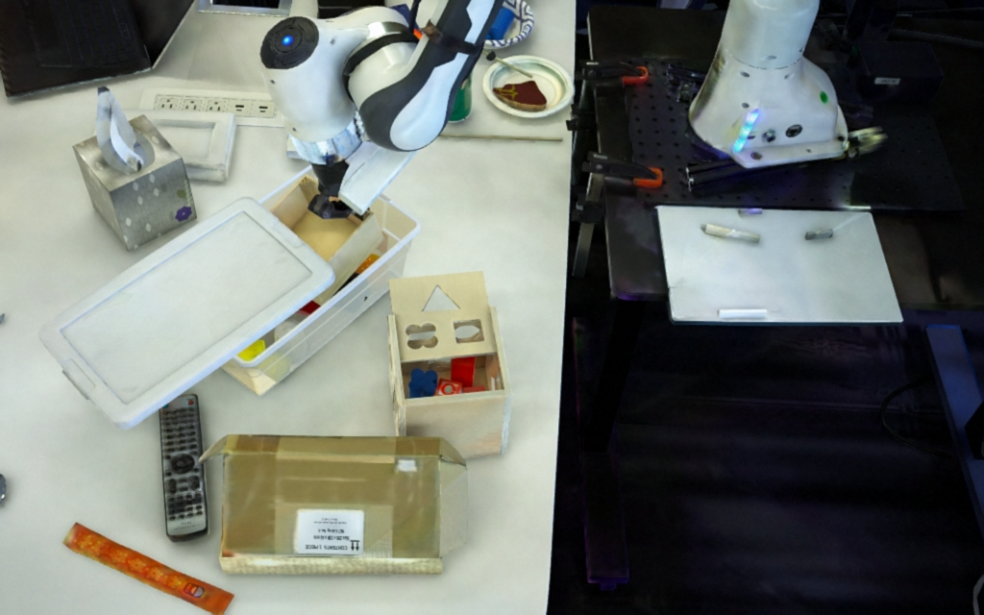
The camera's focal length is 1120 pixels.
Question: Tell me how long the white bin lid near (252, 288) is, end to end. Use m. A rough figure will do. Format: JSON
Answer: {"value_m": 0.3}

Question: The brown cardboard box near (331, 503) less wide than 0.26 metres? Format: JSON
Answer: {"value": true}

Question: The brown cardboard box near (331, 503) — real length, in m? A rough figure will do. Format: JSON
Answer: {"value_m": 0.3}

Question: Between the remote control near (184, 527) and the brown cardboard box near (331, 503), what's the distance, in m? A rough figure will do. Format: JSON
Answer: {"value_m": 0.2}

